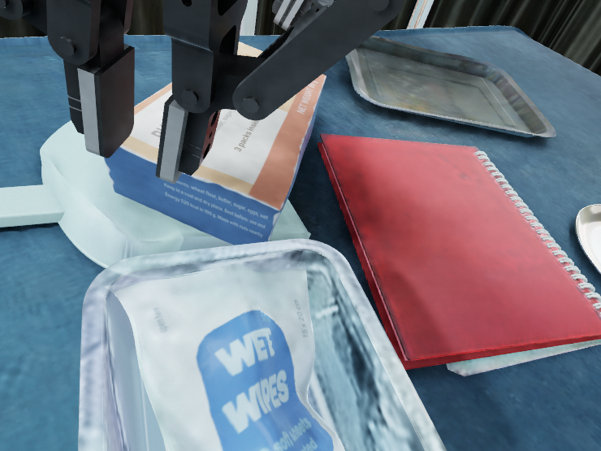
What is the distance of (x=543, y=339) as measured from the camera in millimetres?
251

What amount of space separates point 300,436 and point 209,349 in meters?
0.050

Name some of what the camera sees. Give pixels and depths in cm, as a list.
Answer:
- red spiral notebook [438, 284]: 26.3 cm
- silver metal tray [397, 69]: 52.0 cm

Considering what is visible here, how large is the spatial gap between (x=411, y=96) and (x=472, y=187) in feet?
0.563

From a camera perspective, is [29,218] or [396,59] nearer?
[29,218]

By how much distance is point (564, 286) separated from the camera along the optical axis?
290 mm

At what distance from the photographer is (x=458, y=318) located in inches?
9.74

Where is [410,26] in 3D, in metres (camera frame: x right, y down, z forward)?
(0.253, -0.457, 0.905)

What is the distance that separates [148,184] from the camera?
0.217 m

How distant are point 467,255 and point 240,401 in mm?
197

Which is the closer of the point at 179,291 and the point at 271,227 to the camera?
the point at 179,291

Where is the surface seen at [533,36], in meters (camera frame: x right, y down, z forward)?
(0.524, -0.424, 0.867)

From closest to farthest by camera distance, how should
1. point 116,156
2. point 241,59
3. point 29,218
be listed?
point 241,59, point 116,156, point 29,218

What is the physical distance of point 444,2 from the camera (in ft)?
2.853

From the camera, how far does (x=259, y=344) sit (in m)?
0.169

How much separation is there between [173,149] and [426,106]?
388mm

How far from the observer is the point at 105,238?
225 mm

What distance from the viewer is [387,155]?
0.356m
